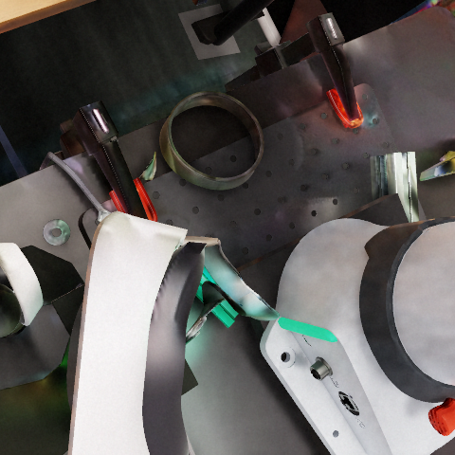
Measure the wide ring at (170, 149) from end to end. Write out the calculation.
Actual size ≈ 8.3 cm
Edge pixels: (169, 113), (256, 167)
Size in pixels = √((256 - 169)² + (167 - 113)²) = 102 px
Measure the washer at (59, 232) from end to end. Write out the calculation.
Actual size ≈ 2.0 cm
Edge pixels: (42, 232), (69, 232)
Size in pixels = 69 - 42 = 27 px
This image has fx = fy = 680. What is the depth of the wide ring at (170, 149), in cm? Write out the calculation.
Distance from the camera = focal length × actual size / size in pixels = 680 × 8.3 / 102 = 55.3 cm
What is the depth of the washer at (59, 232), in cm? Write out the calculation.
Distance from the camera = focal length × actual size / size in pixels = 680 × 2.0 / 27 = 50.4 cm
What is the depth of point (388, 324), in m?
0.436
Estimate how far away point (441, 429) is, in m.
0.461
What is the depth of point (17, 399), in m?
0.510
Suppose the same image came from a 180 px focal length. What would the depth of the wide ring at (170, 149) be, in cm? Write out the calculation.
Distance from the camera = focal length × actual size / size in pixels = 180 × 8.3 / 102 = 14.6 cm
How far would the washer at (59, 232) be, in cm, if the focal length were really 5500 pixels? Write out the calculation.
Distance from the camera = focal length × actual size / size in pixels = 5500 × 2.0 / 27 = 407.4 cm
